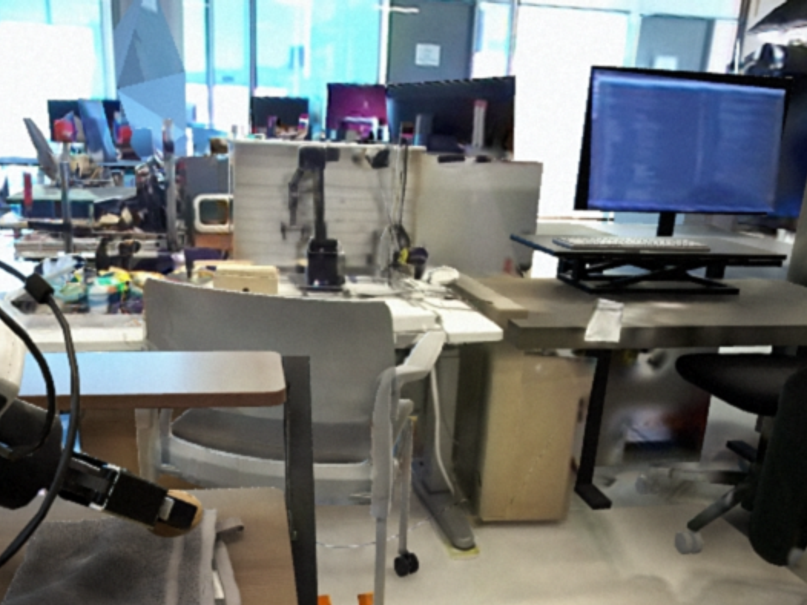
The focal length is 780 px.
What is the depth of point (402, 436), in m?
1.701
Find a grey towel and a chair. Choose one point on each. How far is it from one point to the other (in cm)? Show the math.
Grey towel: pixel (83, 587), depth ≈ 61.0 cm
Chair: pixel (368, 398), depth ≈ 141.8 cm
Offset in the image plane ≈ 26.4 cm
Depth offset = 141.8 − 61.0 = 80.8 cm
Distance = √(offset in the image plane² + depth offset²) = √(26.4² + 80.8²) = 85.0 cm
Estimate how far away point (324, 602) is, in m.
1.853
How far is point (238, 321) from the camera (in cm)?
136.3
